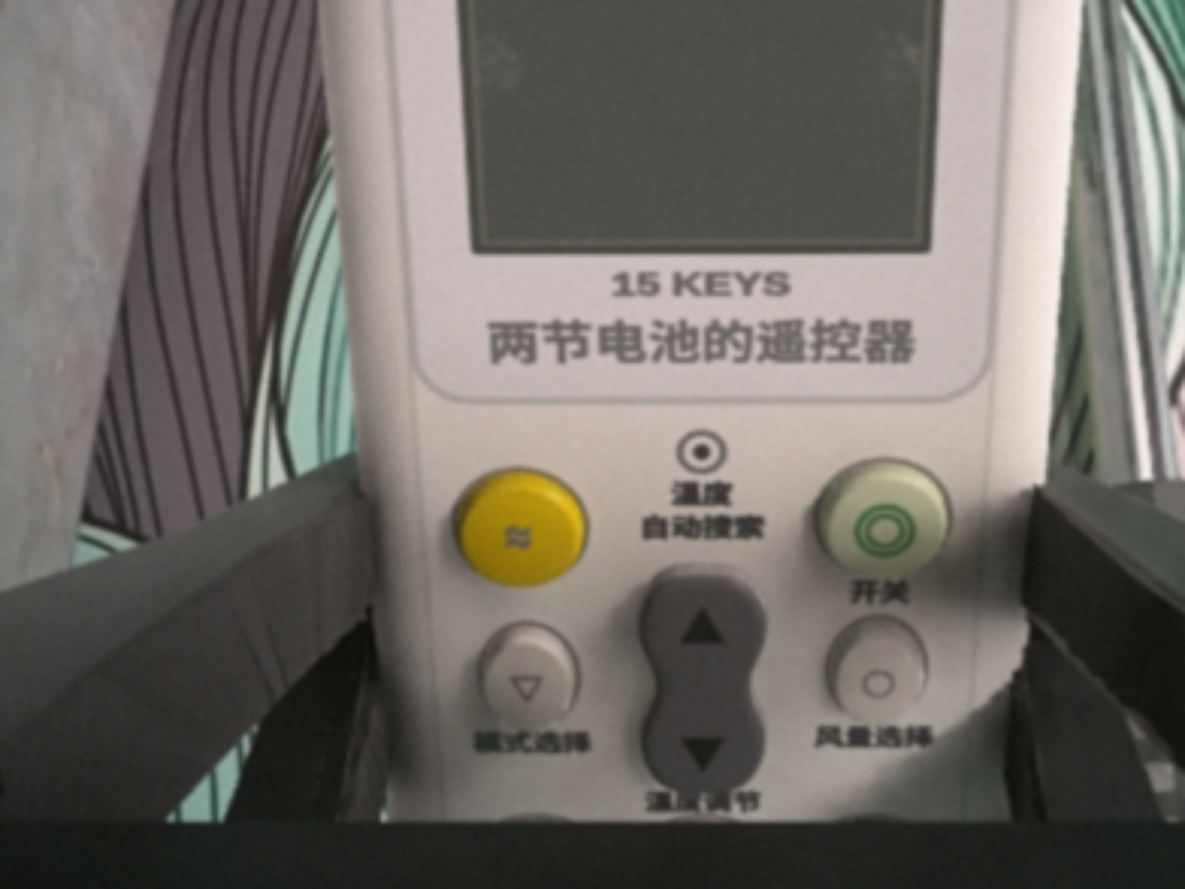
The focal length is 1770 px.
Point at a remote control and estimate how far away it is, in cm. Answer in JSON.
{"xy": [739, 591], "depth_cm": 12.3}
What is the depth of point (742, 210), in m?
0.12
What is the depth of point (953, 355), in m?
0.12
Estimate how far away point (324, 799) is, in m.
0.12
